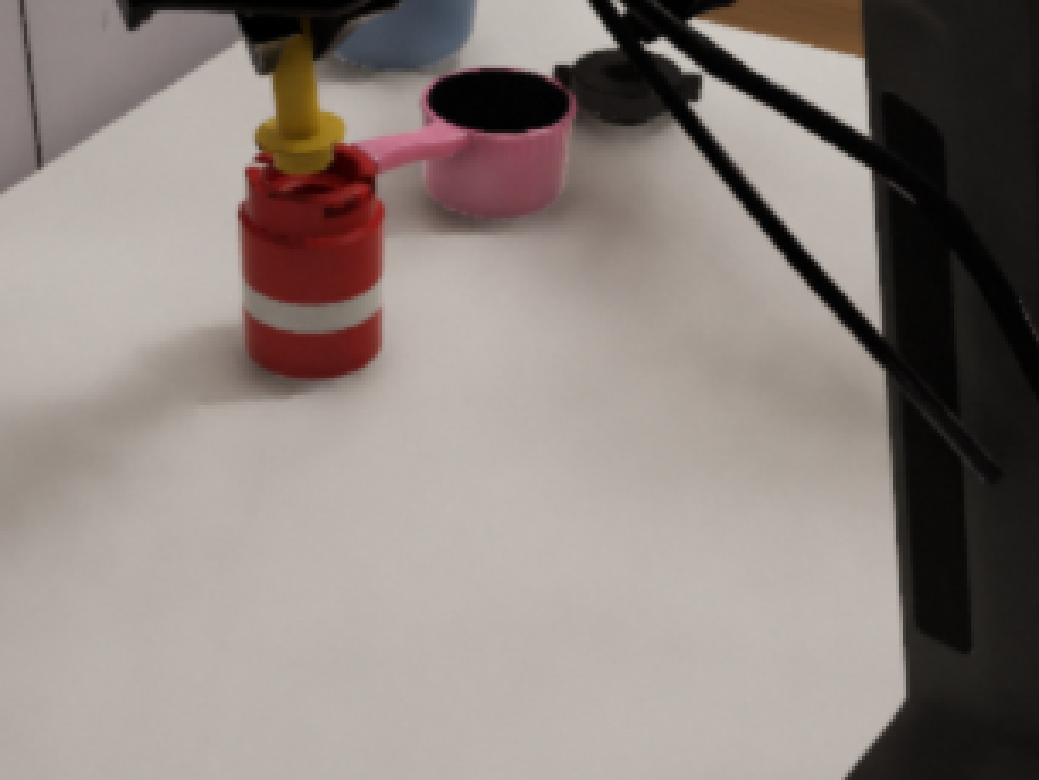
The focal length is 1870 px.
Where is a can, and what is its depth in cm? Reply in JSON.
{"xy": [321, 253], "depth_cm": 87.1}
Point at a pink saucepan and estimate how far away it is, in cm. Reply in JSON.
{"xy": [509, 114], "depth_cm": 109.1}
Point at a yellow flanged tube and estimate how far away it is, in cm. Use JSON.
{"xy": [308, 134], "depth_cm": 84.4}
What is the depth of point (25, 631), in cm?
77.1
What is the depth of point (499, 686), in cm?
74.5
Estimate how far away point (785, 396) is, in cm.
90.6
